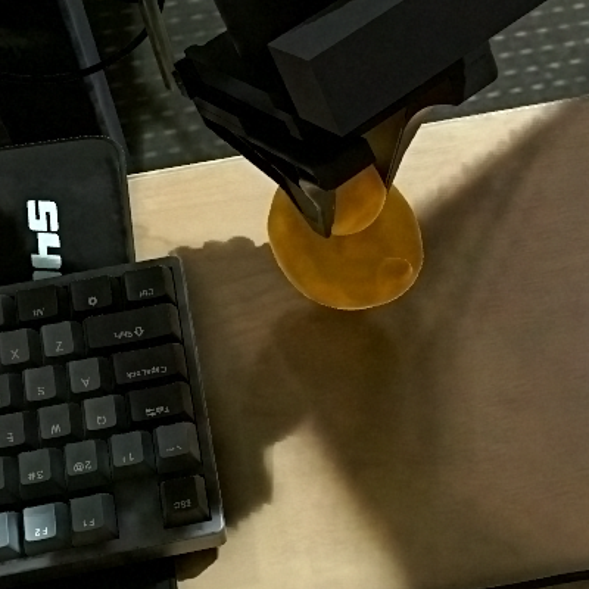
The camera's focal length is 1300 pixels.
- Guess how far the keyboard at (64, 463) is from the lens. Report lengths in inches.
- 21.4 inches.
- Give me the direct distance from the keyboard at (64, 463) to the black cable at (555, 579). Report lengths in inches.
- 8.3 inches.
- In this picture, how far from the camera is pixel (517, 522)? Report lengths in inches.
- 22.1 inches.
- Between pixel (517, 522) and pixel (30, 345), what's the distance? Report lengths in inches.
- 8.8 inches.
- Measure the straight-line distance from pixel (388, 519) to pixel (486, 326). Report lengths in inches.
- 4.0 inches.
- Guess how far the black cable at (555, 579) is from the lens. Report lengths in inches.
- 21.5 inches.
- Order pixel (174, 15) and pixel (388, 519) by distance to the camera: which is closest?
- Pixel (388, 519).
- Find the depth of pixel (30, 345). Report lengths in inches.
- 22.3 inches.
